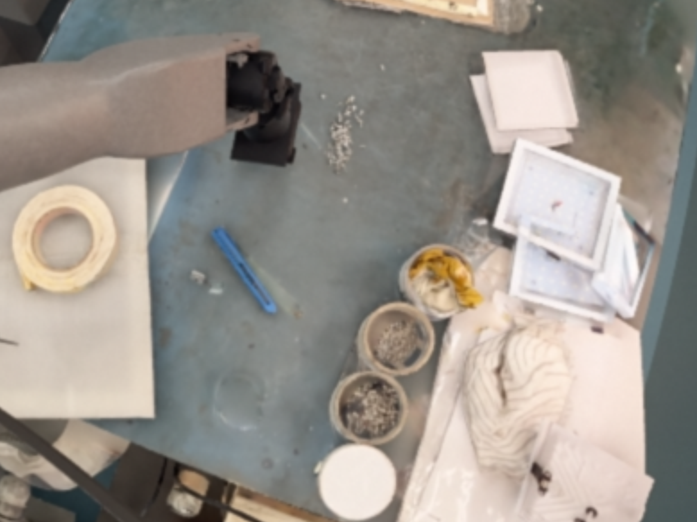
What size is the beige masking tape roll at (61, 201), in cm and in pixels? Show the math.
True span: about 13.7 cm
Opposite edges: (66, 184), (66, 294)
Span in the image = 294 - 184 = 110 px
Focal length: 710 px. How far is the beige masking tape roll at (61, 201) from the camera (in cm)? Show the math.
Depth = focal length * true span / span in the image = 710 * 13.7 / 110 = 88.4 cm
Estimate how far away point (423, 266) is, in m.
0.843
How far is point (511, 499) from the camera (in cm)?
83.0
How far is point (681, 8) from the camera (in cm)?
98.3
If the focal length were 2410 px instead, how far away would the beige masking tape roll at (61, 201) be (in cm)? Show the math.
Depth = focal length * true span / span in the image = 2410 * 13.7 / 110 = 300.2 cm
